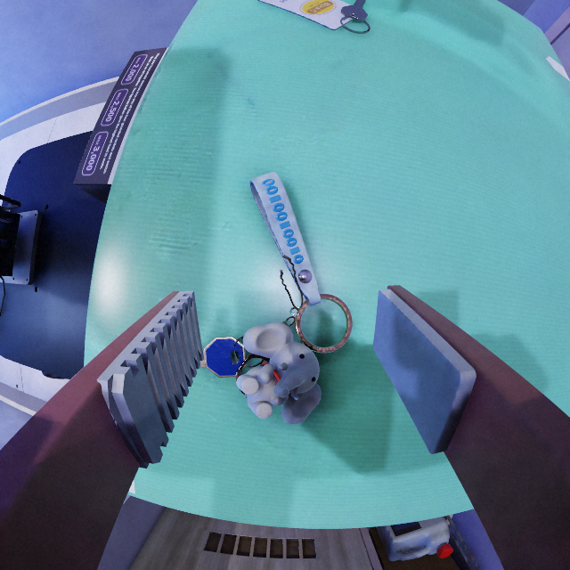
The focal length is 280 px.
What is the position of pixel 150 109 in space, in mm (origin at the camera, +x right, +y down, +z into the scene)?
(-94, -123, 158)

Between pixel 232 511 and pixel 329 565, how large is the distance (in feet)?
1.980

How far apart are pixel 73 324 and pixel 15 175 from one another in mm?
479

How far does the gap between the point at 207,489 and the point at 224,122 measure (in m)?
0.236

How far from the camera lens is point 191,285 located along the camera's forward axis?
0.517ft

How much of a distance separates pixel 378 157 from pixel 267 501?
0.761 feet

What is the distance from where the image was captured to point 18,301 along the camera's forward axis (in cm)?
45.9

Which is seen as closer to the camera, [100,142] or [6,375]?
[100,142]

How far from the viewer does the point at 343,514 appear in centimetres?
14.4

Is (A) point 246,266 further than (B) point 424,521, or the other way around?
(B) point 424,521

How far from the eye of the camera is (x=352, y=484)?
0.146m

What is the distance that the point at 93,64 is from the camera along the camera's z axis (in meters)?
0.611

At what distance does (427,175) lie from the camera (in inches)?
6.34

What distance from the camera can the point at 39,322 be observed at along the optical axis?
45.6 centimetres

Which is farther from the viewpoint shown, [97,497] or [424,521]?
[424,521]

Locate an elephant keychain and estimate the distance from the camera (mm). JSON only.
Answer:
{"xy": [295, 371], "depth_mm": 125}

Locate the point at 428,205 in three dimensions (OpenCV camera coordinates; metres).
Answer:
(0.092, -0.051, 0.161)

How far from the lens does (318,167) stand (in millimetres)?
164

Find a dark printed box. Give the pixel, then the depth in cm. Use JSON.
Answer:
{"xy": [115, 112], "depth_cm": 16.1}
